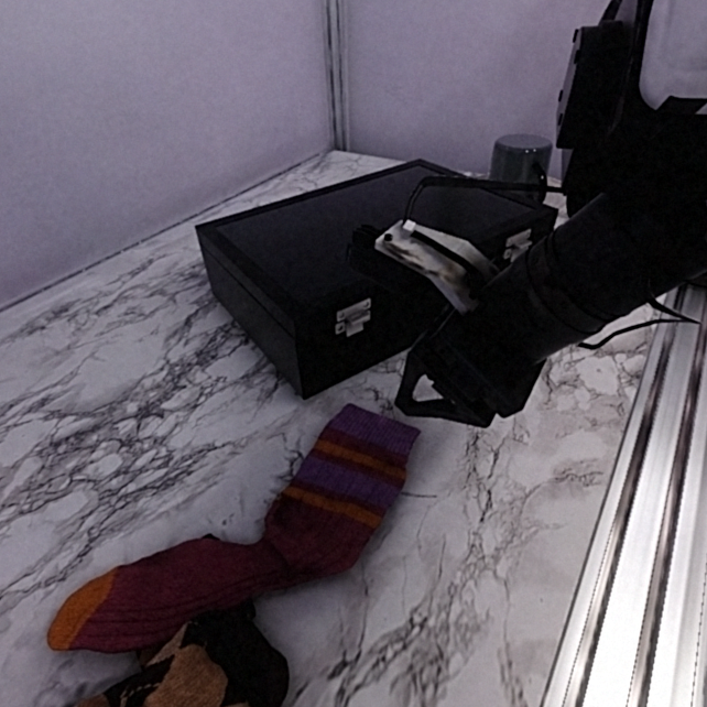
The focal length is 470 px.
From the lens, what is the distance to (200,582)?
319 millimetres

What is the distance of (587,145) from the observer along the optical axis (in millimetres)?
183

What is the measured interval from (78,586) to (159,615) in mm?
78

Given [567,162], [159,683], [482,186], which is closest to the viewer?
[567,162]

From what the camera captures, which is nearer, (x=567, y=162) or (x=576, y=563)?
(x=567, y=162)

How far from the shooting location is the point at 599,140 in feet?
0.568

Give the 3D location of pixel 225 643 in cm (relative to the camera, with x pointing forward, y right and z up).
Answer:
(27.3, -7.6, -17.1)

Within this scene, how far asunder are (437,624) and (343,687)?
70 mm

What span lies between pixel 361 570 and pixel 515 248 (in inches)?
14.98

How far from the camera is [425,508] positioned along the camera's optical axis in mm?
366

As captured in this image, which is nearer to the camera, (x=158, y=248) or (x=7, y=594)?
(x=7, y=594)

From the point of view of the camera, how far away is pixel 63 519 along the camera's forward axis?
0.368 meters

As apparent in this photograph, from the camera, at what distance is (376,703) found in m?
0.272

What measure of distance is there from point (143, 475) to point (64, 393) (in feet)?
0.518

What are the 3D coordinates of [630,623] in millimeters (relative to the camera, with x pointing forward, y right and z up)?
(302, 178, -174)

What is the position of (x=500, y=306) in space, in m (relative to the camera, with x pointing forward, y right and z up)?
(0.260, 0.082, 0.026)

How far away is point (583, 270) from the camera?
0.724 ft

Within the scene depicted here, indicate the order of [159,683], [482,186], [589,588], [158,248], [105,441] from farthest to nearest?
[158,248] > [105,441] > [589,588] > [482,186] > [159,683]

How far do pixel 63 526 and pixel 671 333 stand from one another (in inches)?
25.16

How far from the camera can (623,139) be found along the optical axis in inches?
6.52

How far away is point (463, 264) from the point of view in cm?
26.9

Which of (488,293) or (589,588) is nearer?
(488,293)

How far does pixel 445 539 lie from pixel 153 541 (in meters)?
0.221
